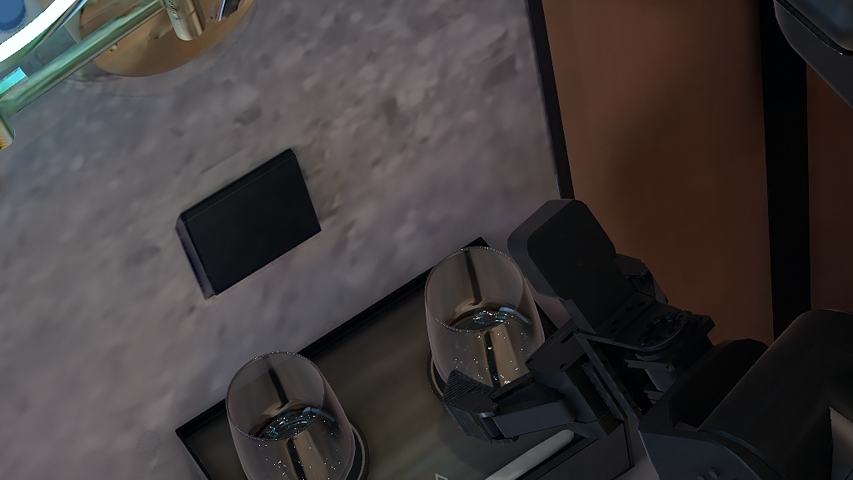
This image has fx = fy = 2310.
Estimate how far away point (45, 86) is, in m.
1.23
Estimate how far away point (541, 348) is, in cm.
145.1
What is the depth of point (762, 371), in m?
1.26
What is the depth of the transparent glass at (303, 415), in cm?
156.6
